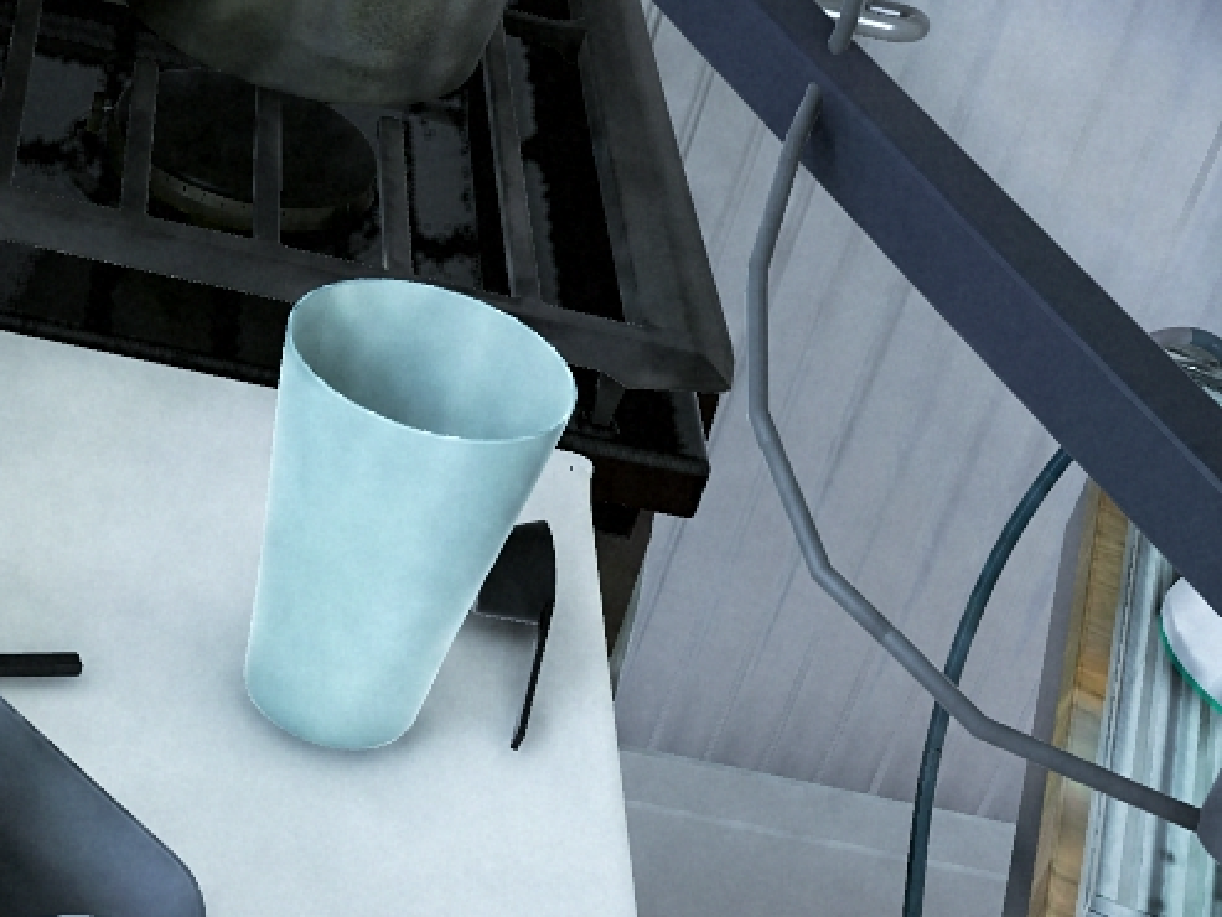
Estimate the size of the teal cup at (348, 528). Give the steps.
Physical span ≈ 14.4 cm
Edges: (259, 708), (465, 295)
Apparent span = sqrt((465 - 259)^2 + (708 - 295)^2) = 462 px
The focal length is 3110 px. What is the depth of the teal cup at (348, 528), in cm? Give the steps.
Depth = focal length * physical span / apparent span = 3110 * 14.4 / 462 = 96.9 cm
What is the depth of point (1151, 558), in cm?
128.7
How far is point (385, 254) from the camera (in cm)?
118.1
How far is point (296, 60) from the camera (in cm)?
125.2
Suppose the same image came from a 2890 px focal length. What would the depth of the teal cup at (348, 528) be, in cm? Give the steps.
Depth = focal length * physical span / apparent span = 2890 * 14.4 / 462 = 90.1 cm
